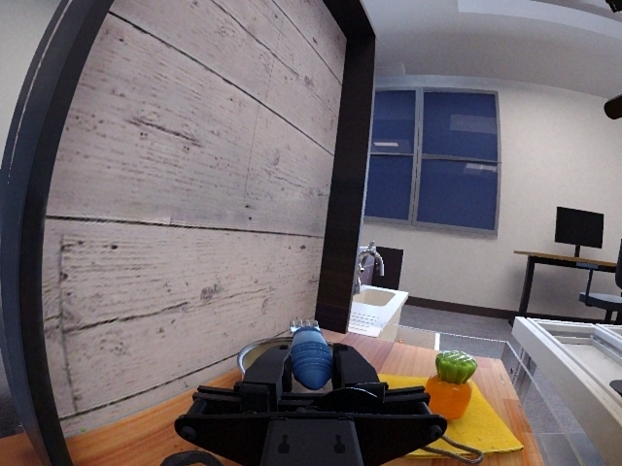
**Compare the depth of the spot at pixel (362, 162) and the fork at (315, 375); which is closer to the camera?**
The fork at (315, 375).

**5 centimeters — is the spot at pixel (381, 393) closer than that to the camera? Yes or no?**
No.

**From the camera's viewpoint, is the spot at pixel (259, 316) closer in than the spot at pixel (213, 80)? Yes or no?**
No.

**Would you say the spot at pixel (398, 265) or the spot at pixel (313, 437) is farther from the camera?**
The spot at pixel (398, 265).

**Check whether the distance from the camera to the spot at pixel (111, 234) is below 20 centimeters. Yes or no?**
Yes.

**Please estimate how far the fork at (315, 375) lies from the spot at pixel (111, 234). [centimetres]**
12.7 centimeters.

